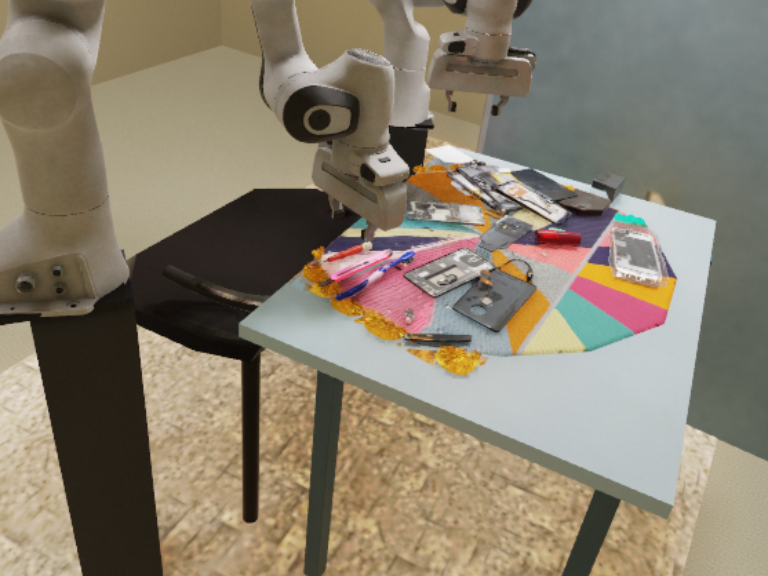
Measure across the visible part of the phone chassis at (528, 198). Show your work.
Real span ~ 15.9 cm
Edges: (502, 184), (566, 220)
Span in pixels = sqrt((566 - 502)**2 + (220 - 184)**2) = 73 px
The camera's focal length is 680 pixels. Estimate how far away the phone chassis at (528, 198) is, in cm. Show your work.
Distance from the camera = focal length * real span / span in pixels = 680 * 15.9 / 73 = 148.1 cm
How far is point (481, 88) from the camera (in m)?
1.324
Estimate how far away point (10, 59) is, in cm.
74.9
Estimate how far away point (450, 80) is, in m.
1.314
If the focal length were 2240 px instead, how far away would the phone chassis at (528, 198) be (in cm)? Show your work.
Distance from the camera = focal length * real span / span in pixels = 2240 * 15.9 / 73 = 487.9 cm
